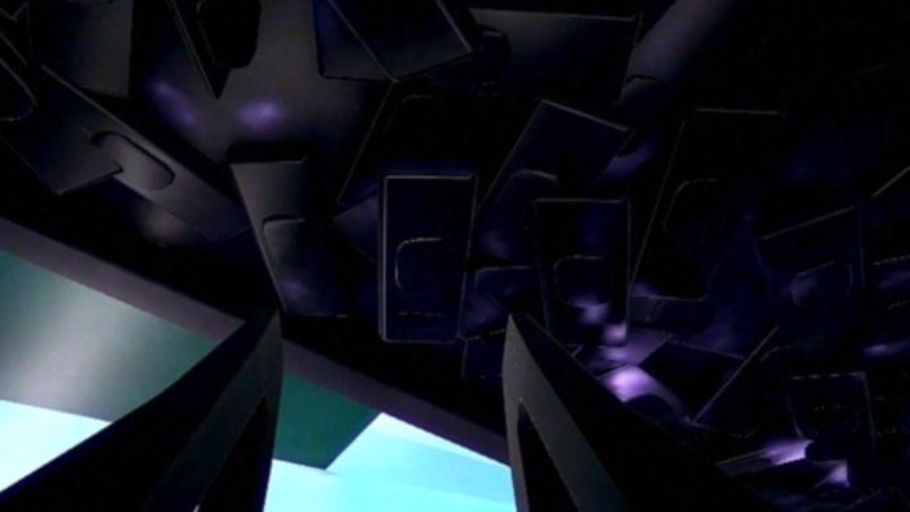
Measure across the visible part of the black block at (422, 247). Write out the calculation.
Real size ≈ 1.6 cm
Edge pixels: (378, 247), (468, 249)
Apparent size = √((468 - 378)² + (249 - 247)²) = 90 px
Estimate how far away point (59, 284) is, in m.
0.193
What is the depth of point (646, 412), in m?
0.165
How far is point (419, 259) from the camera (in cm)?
11.6
